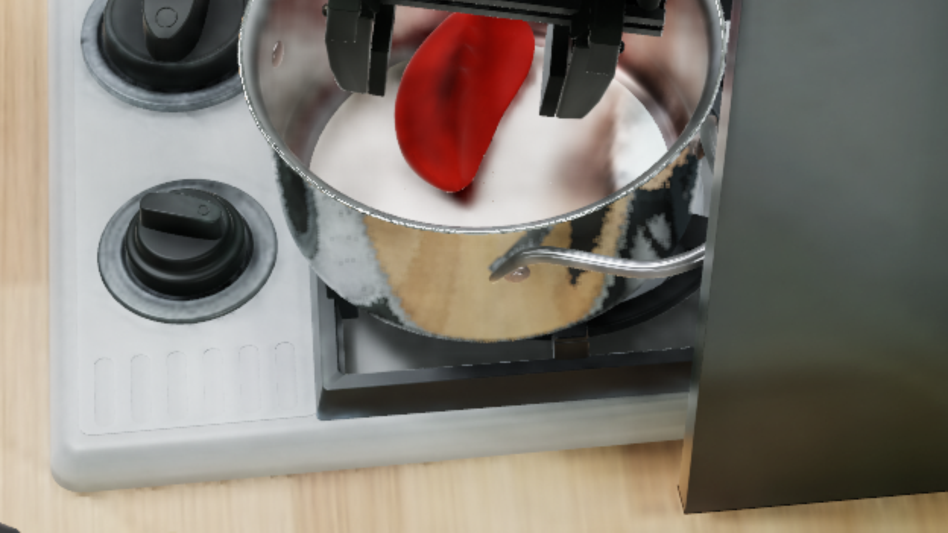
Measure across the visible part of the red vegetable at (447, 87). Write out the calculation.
Physical span: about 3.0 cm
Endpoints: (407, 66), (502, 116)
Span in the image = sqrt((502 - 407)^2 + (116 - 66)^2) = 107 px
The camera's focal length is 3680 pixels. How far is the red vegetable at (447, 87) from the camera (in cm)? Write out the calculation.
Distance = focal length * physical span / span in the image = 3680 * 3.0 / 107 = 103.2 cm
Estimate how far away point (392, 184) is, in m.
1.014
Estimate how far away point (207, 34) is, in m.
1.066
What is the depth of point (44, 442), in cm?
100.5
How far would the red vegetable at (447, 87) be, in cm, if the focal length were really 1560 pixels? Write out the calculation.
Distance = focal length * physical span / span in the image = 1560 * 3.0 / 107 = 43.7 cm
